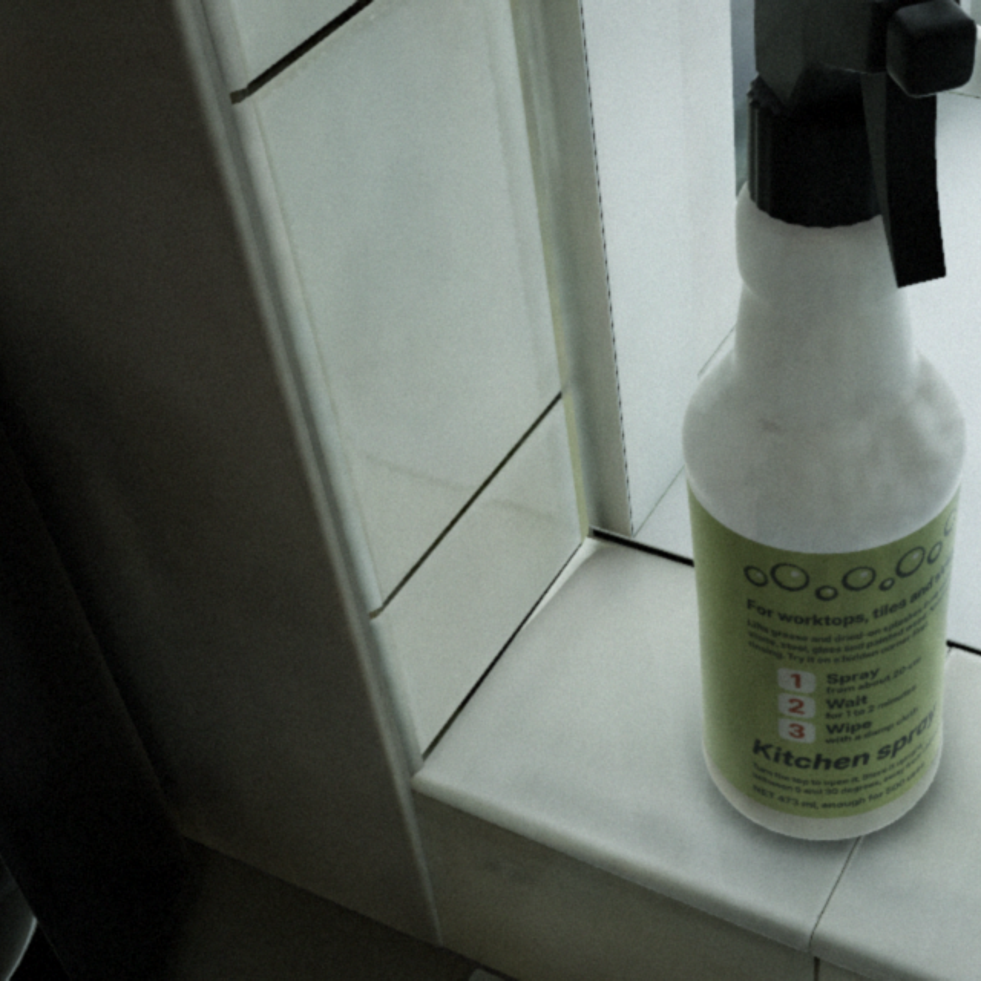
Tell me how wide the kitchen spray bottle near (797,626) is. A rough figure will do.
The kitchen spray bottle near (797,626): about 6 centimeters.
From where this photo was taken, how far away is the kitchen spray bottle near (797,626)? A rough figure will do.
Approximately 38 centimeters.
